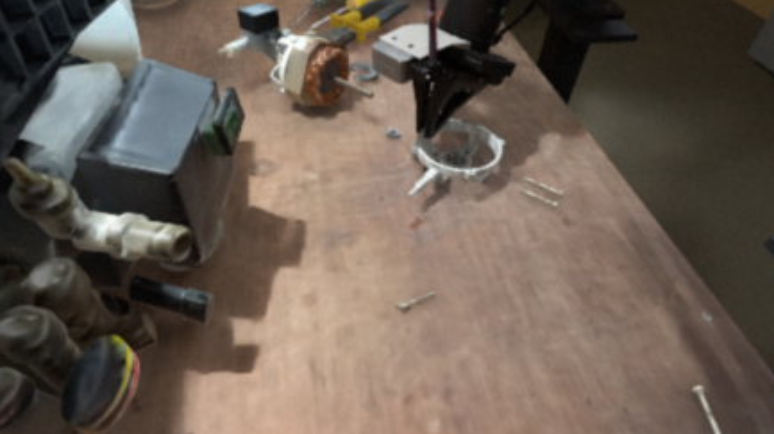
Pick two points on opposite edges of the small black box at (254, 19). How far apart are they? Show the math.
Real span ≈ 4.7 cm
Opposite edges: (237, 19), (278, 19)
Span in the image = 278 − 237 = 41 px
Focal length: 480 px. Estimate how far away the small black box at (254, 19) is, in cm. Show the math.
Depth = focal length × real span ÷ span in the image = 480 × 4.7 ÷ 41 = 55.0 cm
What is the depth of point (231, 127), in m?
0.347
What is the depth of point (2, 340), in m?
0.239
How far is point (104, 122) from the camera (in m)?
0.310
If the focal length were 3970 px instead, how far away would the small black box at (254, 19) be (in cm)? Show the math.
Depth = focal length × real span ÷ span in the image = 3970 × 4.7 ÷ 41 = 455.1 cm
